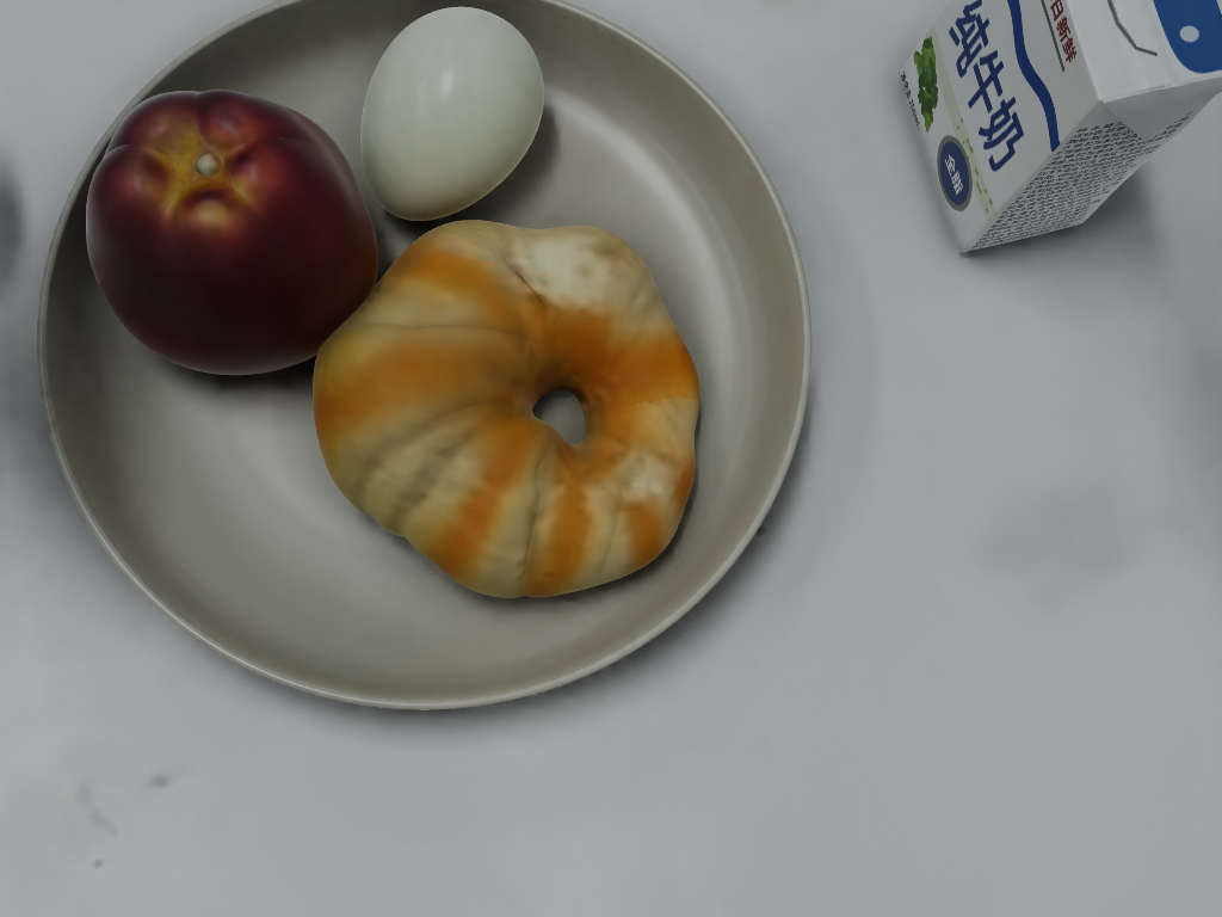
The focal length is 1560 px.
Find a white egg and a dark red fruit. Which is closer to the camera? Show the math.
White egg: pixel (432, 114), depth: about 41.9 cm
Dark red fruit: pixel (215, 259), depth: about 37.1 cm
Comparison: 37.1 < 41.9
Closer to the camera: dark red fruit
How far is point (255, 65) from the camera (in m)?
0.452
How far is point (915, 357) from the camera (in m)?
0.470
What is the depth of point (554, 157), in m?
0.468
